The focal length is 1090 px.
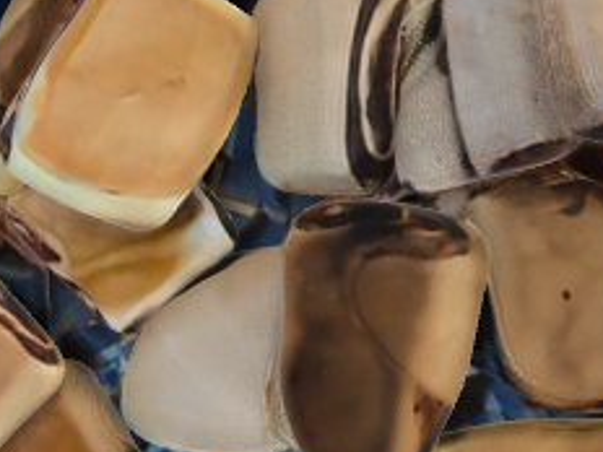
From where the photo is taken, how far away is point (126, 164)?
0.540 m

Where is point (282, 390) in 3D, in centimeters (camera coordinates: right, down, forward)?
(-0.9, 7.7, 51.1)

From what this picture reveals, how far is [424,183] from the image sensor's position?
19.50 inches

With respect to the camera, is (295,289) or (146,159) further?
(146,159)

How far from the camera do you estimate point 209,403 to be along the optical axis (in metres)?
0.525

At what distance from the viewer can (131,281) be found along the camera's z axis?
0.580 m

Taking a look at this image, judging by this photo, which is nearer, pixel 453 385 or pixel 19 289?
pixel 453 385

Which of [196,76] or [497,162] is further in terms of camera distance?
[196,76]

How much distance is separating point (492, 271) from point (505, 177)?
43 mm

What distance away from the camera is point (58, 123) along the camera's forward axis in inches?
20.82

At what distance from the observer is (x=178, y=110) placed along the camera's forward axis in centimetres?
54.3

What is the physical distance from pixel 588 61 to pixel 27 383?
1.034ft

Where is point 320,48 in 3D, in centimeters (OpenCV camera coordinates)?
(0.9, -8.4, 51.4)

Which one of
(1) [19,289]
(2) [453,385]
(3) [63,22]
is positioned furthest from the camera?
(1) [19,289]

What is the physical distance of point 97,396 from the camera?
0.580 m

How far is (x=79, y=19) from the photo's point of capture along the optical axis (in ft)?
1.750

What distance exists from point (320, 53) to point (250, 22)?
59 millimetres

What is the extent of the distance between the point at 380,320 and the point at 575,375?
0.309ft

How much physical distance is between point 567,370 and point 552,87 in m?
0.137

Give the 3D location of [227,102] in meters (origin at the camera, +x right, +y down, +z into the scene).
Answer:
(-0.036, -0.062, 0.551)

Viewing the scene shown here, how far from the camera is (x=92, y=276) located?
58.5 cm

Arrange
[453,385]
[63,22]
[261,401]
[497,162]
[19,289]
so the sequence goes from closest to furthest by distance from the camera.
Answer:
1. [497,162]
2. [453,385]
3. [261,401]
4. [63,22]
5. [19,289]

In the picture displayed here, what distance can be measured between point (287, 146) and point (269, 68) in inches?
1.65
